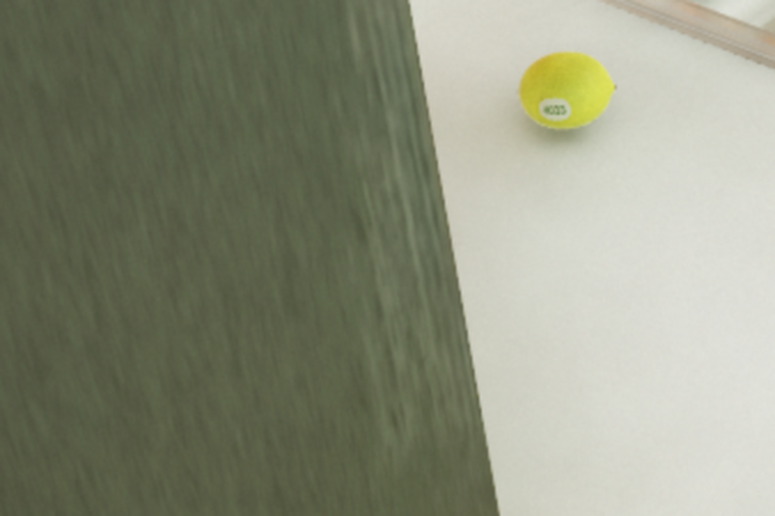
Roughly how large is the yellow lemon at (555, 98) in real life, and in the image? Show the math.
Real span ≈ 5.7 cm
Edges: (534, 120), (594, 59)
Apparent span = √((594 - 534)² + (120 - 59)²) = 86 px
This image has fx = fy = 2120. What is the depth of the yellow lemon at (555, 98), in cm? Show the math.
Distance from the camera = focal length × real span / apparent span = 2120 × 5.7 / 86 = 140.5 cm
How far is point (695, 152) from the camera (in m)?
1.387
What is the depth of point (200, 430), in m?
0.757
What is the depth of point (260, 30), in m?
0.713
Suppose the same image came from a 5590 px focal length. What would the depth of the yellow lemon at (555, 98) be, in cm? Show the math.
Distance from the camera = focal length × real span / apparent span = 5590 × 5.7 / 86 = 370.5 cm
